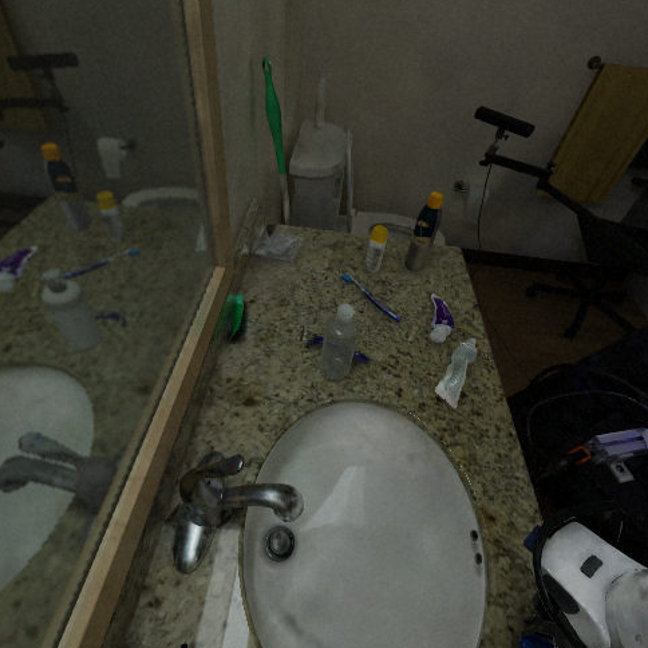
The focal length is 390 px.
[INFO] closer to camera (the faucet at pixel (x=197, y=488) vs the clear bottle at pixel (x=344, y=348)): The faucet.
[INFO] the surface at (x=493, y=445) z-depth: 66.6 cm.
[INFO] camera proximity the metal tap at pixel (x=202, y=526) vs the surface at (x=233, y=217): The metal tap at pixel (x=202, y=526).
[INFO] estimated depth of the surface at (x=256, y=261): 93.7 cm.
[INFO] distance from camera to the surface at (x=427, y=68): 172.4 cm.
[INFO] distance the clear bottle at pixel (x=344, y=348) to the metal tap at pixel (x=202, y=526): 33.0 cm.
